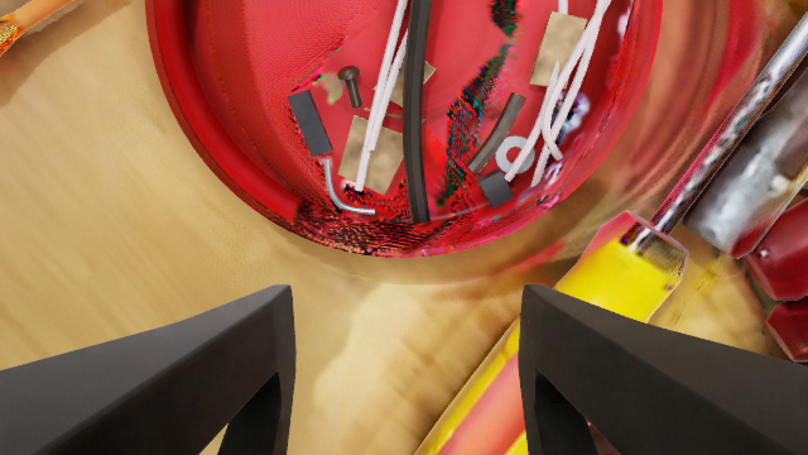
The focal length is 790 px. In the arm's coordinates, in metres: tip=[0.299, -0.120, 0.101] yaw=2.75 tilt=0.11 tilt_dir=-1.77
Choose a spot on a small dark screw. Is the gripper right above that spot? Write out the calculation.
Small dark screw: pixel (351, 72)
Spot straight below the gripper: (413, 184)
Offset right in the picture: about -0.014 m
Offset up in the picture: about 0.027 m
Picture right, in the arm's axes = (cos(yaw), sin(yaw)) = (cos(2.75), sin(2.75)) = (-0.924, 0.382)
Picture up, in the arm's axes = (-sin(yaw), cos(yaw)) = (-0.382, -0.924)
Move = offset right * picture right + offset up * picture up = -0.014 * (-0.924, 0.382) + 0.027 * (-0.382, -0.924) = (0.003, -0.030) m
Goal = tip + move = (0.299, -0.120) + (0.003, -0.030) = (0.302, -0.150) m
Distance to move = sqrt(0.003^2 + (-0.030)^2) = 0.030 m
Lined up (within 0.02 m)? 0.030 >= 0.02, so no
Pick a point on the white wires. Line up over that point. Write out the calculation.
White wires: pixel (588, 42)
Spot straight below the gripper: (413, 184)
Offset right in the picture: about 0.041 m
Offset up in the picture: about 0.034 m
Picture right, in the arm's axes = (cos(yaw), sin(yaw)) = (cos(2.75), sin(2.75)) = (-0.924, 0.382)
Picture up, in the arm's axes = (-sin(yaw), cos(yaw)) = (-0.382, -0.924)
Move = offset right * picture right + offset up * picture up = 0.041 * (-0.924, 0.382) + 0.034 * (-0.382, -0.924) = (-0.051, -0.016) m
Goal = tip + move = (0.299, -0.120) + (-0.051, -0.016) = (0.248, -0.136) m
Distance to move = sqrt((-0.051)^2 + (-0.016)^2) = 0.053 m
Lined up before moving (within 0.02 m)? 0.053 >= 0.02, so no
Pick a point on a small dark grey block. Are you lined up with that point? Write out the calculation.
Small dark grey block: pixel (313, 140)
Spot straight below the gripper: (413, 184)
Offset right in the picture: about -0.025 m
Offset up in the picture: about 0.010 m
Picture right, in the arm's axes = (cos(yaw), sin(yaw)) = (cos(2.75), sin(2.75)) = (-0.924, 0.382)
Picture up, in the arm's axes = (-sin(yaw), cos(yaw)) = (-0.382, -0.924)
Move = offset right * picture right + offset up * picture up = -0.025 * (-0.924, 0.382) + 0.010 * (-0.382, -0.924) = (0.019, -0.019) m
Goal = tip + move = (0.299, -0.120) + (0.019, -0.019) = (0.318, -0.139) m
Distance to move = sqrt(0.019^2 + (-0.019)^2) = 0.027 m
Lined up (within 0.02 m)? 0.027 >= 0.02, so no
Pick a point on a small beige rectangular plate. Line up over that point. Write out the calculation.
Small beige rectangular plate: pixel (562, 33)
Spot straight below the gripper: (413, 184)
Offset right in the picture: about 0.035 m
Offset up in the picture: about 0.036 m
Picture right, in the arm's axes = (cos(yaw), sin(yaw)) = (cos(2.75), sin(2.75)) = (-0.924, 0.382)
Picture up, in the arm's axes = (-sin(yaw), cos(yaw)) = (-0.382, -0.924)
Move = offset right * picture right + offset up * picture up = 0.035 * (-0.924, 0.382) + 0.036 * (-0.382, -0.924) = (-0.046, -0.020) m
Goal = tip + move = (0.299, -0.120) + (-0.046, -0.020) = (0.253, -0.140) m
Distance to move = sqrt((-0.046)^2 + (-0.020)^2) = 0.050 m
Lined up before moving (within 0.02 m)? 0.050 >= 0.02, so no
